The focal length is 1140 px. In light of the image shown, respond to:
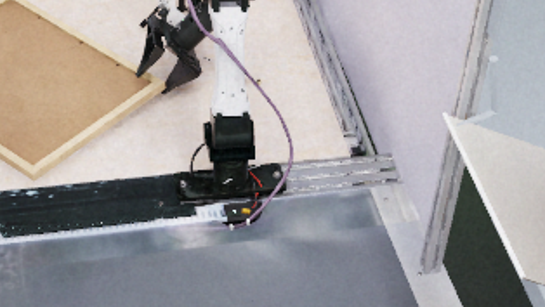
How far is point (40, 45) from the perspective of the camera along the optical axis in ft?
7.73

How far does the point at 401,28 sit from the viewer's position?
6.796ft

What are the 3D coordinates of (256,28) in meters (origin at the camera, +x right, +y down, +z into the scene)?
(-0.034, -0.269, 2.478)

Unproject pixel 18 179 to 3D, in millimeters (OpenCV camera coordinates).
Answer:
(-456, 47, 2099)

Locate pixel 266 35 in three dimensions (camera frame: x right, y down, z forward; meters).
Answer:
(-0.012, -0.253, 2.461)

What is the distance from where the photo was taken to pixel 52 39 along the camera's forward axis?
7.782 ft

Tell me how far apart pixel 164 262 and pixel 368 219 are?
37.9 cm

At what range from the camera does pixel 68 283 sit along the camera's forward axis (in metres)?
1.92

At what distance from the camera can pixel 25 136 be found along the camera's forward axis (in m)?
2.17

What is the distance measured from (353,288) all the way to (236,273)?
20.0cm

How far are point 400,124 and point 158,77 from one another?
51.9 centimetres

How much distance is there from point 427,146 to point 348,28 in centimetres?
53.6

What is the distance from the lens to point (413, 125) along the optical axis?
2053 millimetres

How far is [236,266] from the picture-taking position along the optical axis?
6.435 ft

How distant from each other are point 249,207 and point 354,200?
195mm

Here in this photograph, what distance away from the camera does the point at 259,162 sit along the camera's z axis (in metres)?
2.17

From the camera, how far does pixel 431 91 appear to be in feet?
6.36

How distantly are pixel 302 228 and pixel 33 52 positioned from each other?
697 millimetres
